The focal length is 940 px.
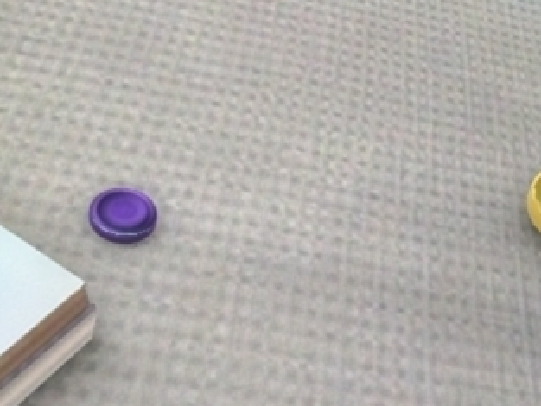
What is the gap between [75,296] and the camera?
1.168 ft

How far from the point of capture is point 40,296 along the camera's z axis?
1.140 ft

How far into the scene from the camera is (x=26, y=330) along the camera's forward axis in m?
0.336

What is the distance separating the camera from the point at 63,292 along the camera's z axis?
1.149 ft

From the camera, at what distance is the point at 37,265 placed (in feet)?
1.171

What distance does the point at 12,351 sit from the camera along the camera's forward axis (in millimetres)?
337

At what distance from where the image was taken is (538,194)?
1.618 feet

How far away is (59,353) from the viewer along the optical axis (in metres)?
0.367
